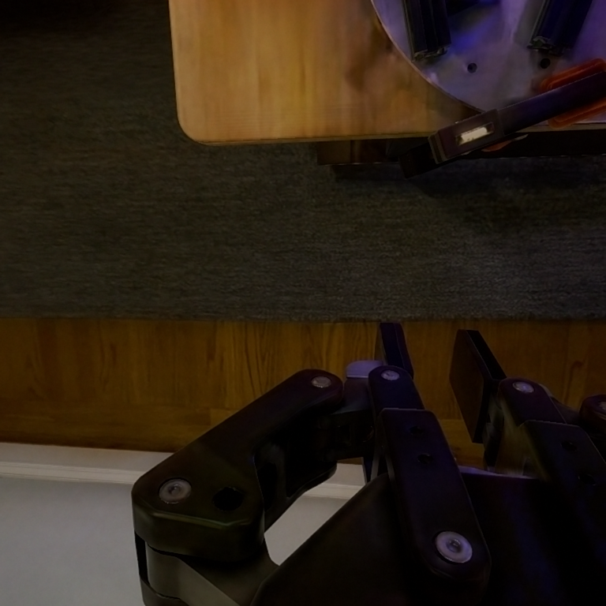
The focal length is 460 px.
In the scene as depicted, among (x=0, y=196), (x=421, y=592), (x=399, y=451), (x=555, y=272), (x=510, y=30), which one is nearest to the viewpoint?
(x=421, y=592)

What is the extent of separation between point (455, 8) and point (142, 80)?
98.9 centimetres

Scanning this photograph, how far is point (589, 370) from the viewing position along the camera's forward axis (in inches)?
42.55

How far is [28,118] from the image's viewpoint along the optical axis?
1.125 meters

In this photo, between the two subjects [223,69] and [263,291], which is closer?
[223,69]

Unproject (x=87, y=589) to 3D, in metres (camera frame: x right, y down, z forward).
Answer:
(-0.390, 0.520, 0.841)

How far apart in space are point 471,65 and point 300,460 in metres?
0.254

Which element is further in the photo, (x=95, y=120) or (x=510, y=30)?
(x=95, y=120)

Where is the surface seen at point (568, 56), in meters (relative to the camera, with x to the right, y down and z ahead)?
(0.150, -0.139, 0.262)

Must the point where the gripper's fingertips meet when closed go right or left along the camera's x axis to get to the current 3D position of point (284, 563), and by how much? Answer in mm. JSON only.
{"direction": "left", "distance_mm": 47}

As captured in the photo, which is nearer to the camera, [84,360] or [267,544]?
[267,544]

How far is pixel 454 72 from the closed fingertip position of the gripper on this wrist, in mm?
190

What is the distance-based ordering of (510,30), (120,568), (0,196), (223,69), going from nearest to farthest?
1. (510,30)
2. (223,69)
3. (120,568)
4. (0,196)

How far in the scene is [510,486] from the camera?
0.292ft

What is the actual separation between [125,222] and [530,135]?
3.039ft

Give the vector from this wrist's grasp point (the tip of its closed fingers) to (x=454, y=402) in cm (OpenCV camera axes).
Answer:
(32.8, 22.7, 97.3)

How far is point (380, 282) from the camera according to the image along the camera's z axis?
3.595ft

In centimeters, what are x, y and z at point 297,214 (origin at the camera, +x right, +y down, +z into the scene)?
(-1.4, -20.8, 108.8)

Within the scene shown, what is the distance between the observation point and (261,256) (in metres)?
1.120

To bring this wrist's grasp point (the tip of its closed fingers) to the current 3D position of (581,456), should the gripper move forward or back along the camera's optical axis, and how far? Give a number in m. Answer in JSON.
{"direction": "back", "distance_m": 0.079}

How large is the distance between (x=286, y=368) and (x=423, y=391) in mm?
346

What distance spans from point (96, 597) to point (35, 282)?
2.537 feet

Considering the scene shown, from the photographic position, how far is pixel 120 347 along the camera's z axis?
1229 mm

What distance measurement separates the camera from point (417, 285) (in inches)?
42.74

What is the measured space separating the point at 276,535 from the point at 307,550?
100.3 centimetres

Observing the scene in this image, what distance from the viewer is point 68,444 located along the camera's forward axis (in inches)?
51.79

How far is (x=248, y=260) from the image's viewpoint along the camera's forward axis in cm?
112.7
